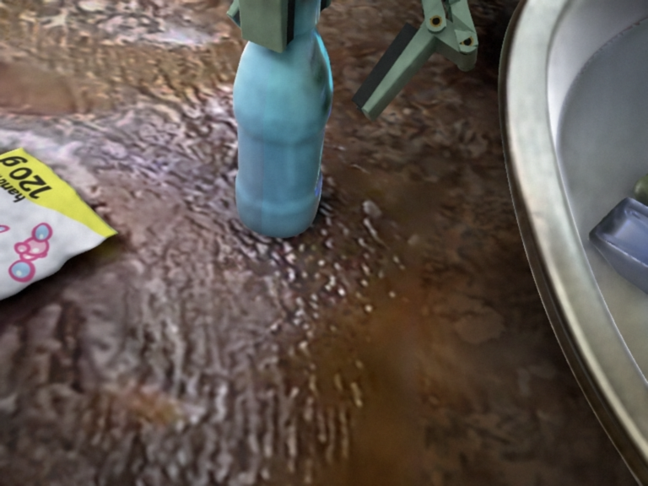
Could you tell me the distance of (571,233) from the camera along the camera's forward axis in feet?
0.78

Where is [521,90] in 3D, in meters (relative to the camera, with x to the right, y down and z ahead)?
(0.087, -0.067, 0.284)

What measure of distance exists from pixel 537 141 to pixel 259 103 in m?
0.14

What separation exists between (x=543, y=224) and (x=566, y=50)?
0.499 feet

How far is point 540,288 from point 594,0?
221 millimetres

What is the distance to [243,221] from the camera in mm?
420

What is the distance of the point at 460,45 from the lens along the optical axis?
328mm

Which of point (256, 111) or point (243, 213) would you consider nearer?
point (256, 111)

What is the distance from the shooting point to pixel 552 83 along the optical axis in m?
0.32

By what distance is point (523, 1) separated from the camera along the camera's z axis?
330 mm

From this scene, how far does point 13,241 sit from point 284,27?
0.678 feet

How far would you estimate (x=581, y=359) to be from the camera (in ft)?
0.68

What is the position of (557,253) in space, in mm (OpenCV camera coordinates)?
(83, 4, 230)

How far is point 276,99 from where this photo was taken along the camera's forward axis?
33.1 centimetres

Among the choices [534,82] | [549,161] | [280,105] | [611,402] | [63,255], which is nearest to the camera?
[611,402]

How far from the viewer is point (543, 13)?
32.2 cm

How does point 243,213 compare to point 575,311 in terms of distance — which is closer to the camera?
point 575,311

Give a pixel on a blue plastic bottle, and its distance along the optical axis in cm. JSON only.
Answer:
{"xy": [287, 117], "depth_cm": 33.7}
